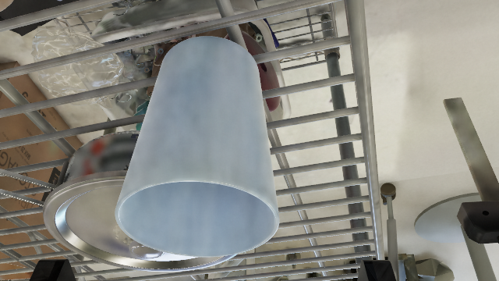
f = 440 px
In gripper-forward terms, how far away is the silver pan located at (109,154) from the tips? Answer: 0.059 meters
Side of the silver pan located at (109,154) with respect to the end effector: left or right? Answer: Left
Looking at the gripper, is the surface at (2,28) off to its left or its right? Answer: Left
For this frame, decide whether the end effector is aligned with the light blue cup located at (211,145) to within 0.017 meters. Reply YES or NO. Answer: NO
How far is the light blue cup located at (211,145) in front of your fingers, counting only the gripper's forward direction? Answer: 0.008 meters
